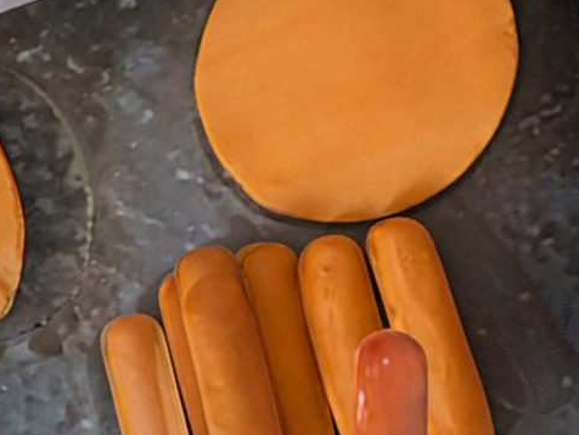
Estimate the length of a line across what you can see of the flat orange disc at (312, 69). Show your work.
Real span ≈ 14.6 cm
Endpoints: (195, 69), (516, 69)
Span in pixels = 516 - 195 = 321 px
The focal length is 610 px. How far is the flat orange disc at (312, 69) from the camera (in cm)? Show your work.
Distance from the camera = focal length × real span / span in pixels = 610 × 14.6 / 321 = 27.7 cm
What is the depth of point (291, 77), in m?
0.279
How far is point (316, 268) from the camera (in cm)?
27.0
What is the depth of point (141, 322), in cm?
30.0
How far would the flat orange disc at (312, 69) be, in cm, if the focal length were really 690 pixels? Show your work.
Distance from the camera = focal length × real span / span in pixels = 690 × 14.6 / 321 = 31.4 cm
